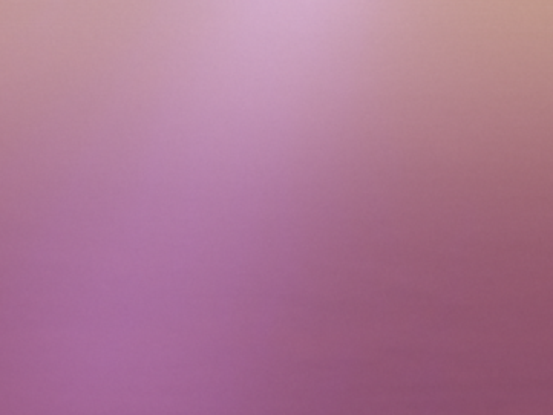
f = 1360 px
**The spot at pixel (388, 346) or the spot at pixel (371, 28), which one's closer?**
spot at pixel (388, 346)

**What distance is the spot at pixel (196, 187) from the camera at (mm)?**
428

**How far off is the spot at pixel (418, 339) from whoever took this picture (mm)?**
365

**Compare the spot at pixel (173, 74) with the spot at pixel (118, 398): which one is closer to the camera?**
spot at pixel (118, 398)

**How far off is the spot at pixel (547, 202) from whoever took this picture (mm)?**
423

